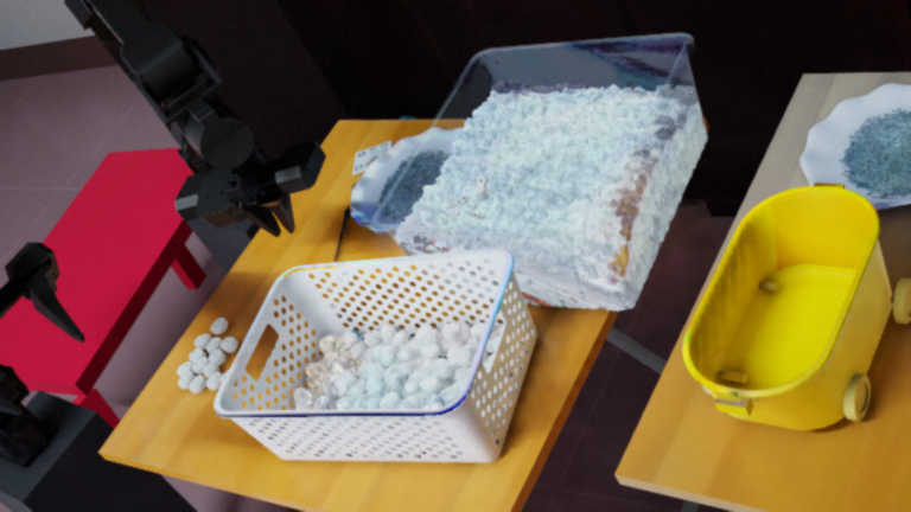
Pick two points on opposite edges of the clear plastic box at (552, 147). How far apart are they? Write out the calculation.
Real span ≈ 30.8 cm
Edge pixels: (444, 100), (679, 202)
Span in the image = √((679 − 444)² + (202 − 100)²) = 256 px
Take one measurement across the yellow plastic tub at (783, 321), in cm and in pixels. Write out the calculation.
Real span ≈ 23.0 cm
Edge pixels: (752, 421), (861, 195)
Span in the image = √((861 − 752)² + (421 − 195)²) = 251 px
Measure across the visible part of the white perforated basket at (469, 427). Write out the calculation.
Real span ≈ 22.0 cm
Edge pixels: (374, 460), (376, 258)
Span in the image = √((376 − 374)² + (460 − 258)²) = 202 px
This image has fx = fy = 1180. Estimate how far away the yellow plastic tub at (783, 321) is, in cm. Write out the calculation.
Depth = focal length × real span / span in the image = 1180 × 23.0 / 251 = 108.1 cm
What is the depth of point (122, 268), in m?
1.959
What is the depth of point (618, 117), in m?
1.328
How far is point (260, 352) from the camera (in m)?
1.445
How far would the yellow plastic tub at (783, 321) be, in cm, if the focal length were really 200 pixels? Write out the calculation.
Depth = focal length × real span / span in the image = 200 × 23.0 / 251 = 18.3 cm
